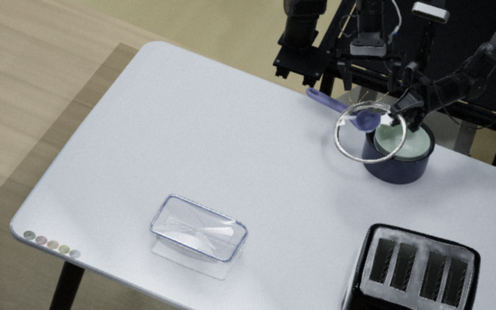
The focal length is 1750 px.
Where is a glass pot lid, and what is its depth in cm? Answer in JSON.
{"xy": [377, 129], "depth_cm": 393.2}
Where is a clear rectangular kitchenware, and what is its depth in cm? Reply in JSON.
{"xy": [228, 239], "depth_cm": 378.1}
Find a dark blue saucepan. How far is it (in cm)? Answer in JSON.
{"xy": [400, 173], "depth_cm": 404.3}
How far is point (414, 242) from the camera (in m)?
3.714
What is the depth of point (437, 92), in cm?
394.0
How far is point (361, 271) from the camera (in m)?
3.637
